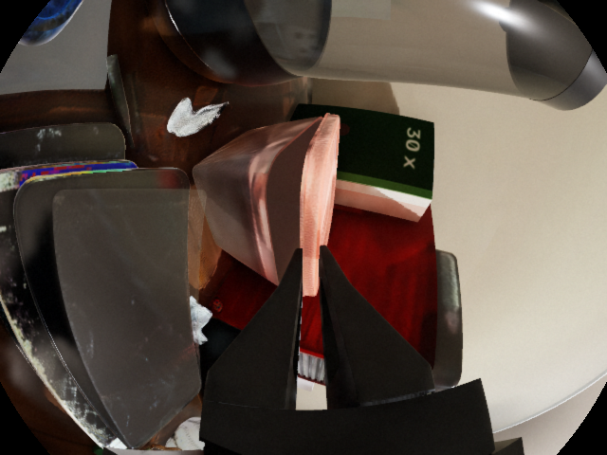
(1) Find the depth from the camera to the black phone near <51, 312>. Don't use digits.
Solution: four centimetres
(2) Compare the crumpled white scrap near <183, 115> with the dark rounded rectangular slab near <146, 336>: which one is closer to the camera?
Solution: the dark rounded rectangular slab
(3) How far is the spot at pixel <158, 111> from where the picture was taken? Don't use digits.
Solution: nine centimetres
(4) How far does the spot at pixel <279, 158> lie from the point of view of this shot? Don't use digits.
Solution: nineteen centimetres
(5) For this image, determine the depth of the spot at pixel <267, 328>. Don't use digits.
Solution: six centimetres
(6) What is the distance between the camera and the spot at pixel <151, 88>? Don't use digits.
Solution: eight centimetres
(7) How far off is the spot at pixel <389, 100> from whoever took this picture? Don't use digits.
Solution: twenty-six centimetres
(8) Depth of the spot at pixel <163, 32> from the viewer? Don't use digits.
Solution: seven centimetres
